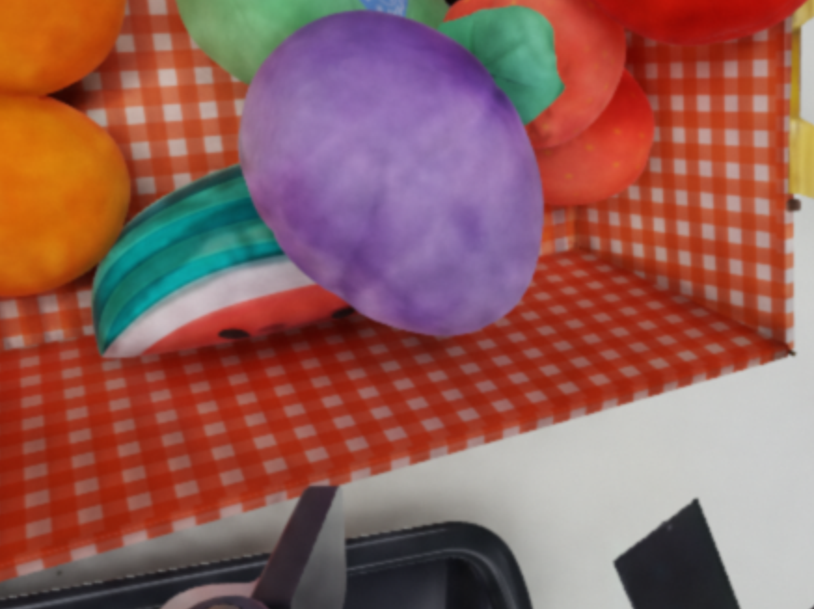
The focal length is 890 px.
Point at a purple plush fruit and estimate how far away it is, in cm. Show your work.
Pixel: (339, 159)
Edges: (290, 33), (502, 316)
Size in pixels = sqrt((502 - 290)^2 + (316 - 33)^2) = 354 px
Physical size ≈ 8.4 cm
Distance = focal length * physical size / size in pixels = 890 * 8.4 / 354 = 21.1 cm
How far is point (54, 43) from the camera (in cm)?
22.2
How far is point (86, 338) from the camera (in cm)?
27.3
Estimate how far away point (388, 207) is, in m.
0.198
